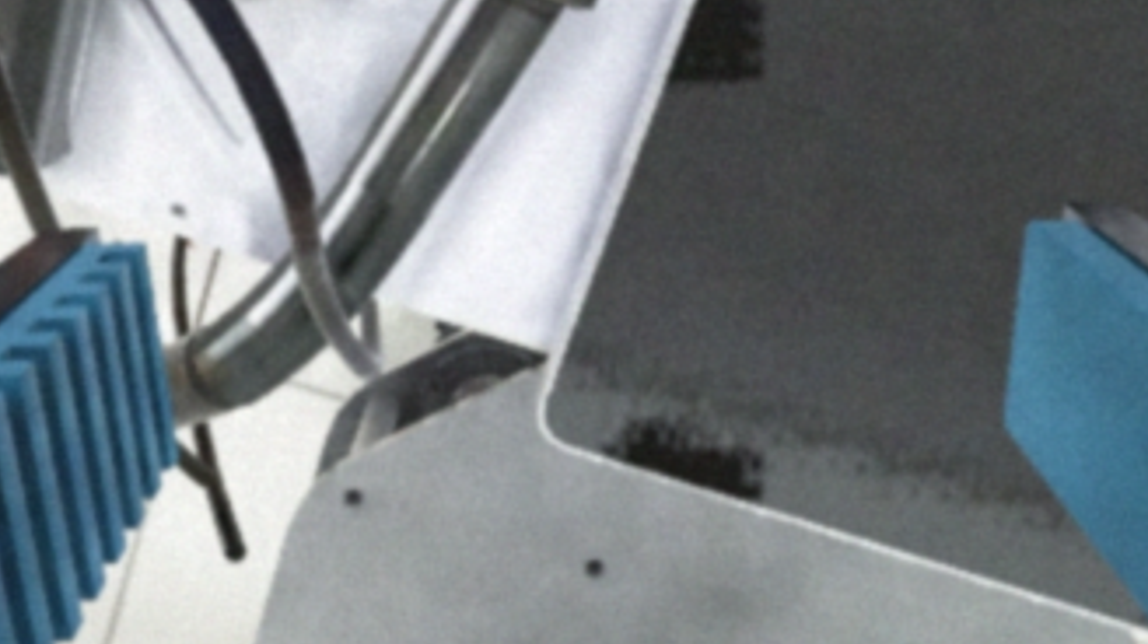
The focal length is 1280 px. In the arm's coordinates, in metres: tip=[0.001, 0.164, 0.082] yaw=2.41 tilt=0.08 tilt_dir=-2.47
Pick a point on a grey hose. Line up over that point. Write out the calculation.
Grey hose: at (488, 29)
Going straight down, the gripper lands at: (553, 81)
Gap right in the image ≈ -0.011 m
Gap up in the image ≈ 0.012 m
Image right, in the arm's axes = (cos(yaw), sin(yaw)) = (cos(2.41), sin(2.41)) = (-0.744, 0.668)
Image up, in the arm's axes = (-sin(yaw), cos(yaw)) = (-0.668, -0.744)
Move = gap right * image right + gap up * image up = -0.011 * (-0.744, 0.668) + 0.012 * (-0.668, -0.744) = (0.000, -0.016) m
Target = tip + move = (0.001, 0.164) + (0.000, -0.016) = (0.001, 0.148) m
Distance to move = sqrt(0.000^2 + (-0.016)^2) = 0.016 m
Lined up to begin with (within 0.02 m)? 0.016 < 0.02, so yes
